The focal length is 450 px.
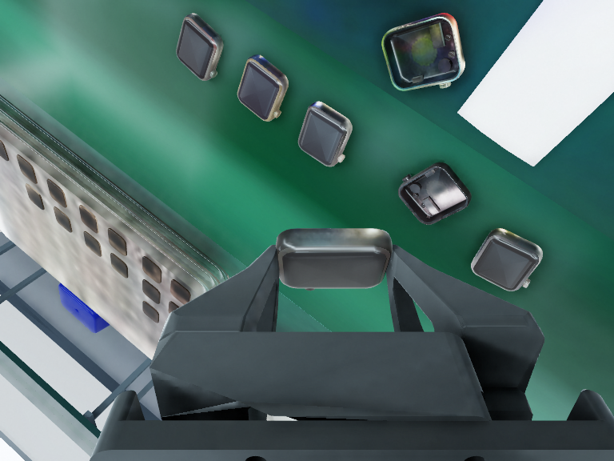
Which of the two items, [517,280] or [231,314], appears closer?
[231,314]

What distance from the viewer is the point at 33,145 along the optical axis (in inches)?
23.46

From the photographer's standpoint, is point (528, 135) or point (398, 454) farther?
point (528, 135)

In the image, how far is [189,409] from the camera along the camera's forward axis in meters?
0.10

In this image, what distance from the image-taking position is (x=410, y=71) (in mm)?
281

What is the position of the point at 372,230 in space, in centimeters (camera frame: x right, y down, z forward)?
(2.5, 0.0, 16.9)

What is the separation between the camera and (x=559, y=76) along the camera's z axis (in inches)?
9.39

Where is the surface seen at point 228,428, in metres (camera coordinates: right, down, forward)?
(-0.015, 0.037, 0.084)

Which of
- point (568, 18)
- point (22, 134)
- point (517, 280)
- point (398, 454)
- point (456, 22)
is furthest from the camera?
point (22, 134)

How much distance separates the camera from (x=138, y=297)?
656 millimetres

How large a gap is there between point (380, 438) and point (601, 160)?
0.791 feet

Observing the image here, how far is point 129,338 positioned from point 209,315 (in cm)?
78.0

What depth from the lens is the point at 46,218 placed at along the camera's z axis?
0.68 meters

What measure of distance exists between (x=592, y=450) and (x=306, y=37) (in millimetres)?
292

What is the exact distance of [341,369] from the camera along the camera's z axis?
0.10m

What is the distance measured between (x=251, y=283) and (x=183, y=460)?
0.06 m

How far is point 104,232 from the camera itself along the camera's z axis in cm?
58.7
